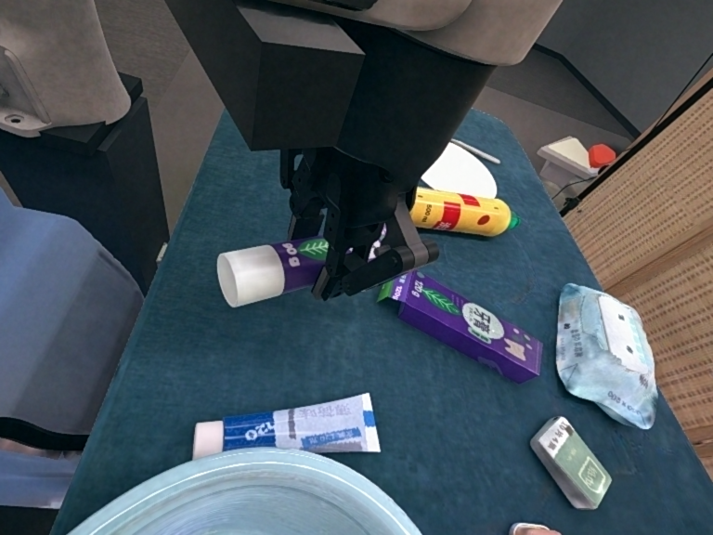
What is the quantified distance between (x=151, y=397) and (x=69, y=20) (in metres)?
0.395

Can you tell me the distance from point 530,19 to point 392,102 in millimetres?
45

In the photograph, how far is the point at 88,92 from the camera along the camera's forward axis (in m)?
0.395

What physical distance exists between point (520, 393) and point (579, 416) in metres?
0.086

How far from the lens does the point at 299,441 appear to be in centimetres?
27.6

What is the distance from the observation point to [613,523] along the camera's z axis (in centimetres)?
35.0

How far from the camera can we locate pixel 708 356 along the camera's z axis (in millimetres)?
848

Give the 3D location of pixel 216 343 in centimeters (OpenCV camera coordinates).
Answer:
(-13.8, 7.5, 32.6)

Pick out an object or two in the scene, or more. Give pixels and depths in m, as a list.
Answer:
- yellow bottle (439,202): 0.490 m
- light blue wet wipes pack (612,354): 0.397 m
- purple toothpaste box (427,314): 0.387 m

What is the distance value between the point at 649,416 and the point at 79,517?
1.882 feet

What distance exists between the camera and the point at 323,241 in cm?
23.7

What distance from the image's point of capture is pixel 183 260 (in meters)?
0.365

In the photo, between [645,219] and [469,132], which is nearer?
[469,132]

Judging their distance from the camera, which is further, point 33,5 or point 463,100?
point 33,5

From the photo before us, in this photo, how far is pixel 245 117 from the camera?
0.259 feet

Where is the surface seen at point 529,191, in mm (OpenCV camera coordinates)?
(385, -168, 731)

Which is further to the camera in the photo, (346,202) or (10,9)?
(10,9)

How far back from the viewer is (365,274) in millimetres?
172
